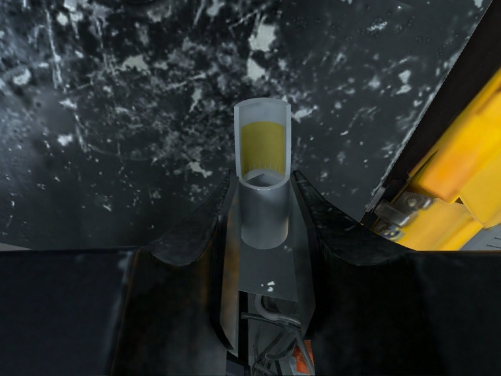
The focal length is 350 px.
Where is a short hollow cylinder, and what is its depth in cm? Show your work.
Position in the image: (273, 123)
Edges: (262, 97), (262, 248)
Span in the image = 248 - 97 = 151 px
Physical span ≈ 6.1 cm
Distance = focal length × physical span / span in the image = 350 × 6.1 / 151 = 14.1 cm
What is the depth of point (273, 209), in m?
0.137
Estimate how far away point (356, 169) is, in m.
0.230
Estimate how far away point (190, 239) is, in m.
0.085
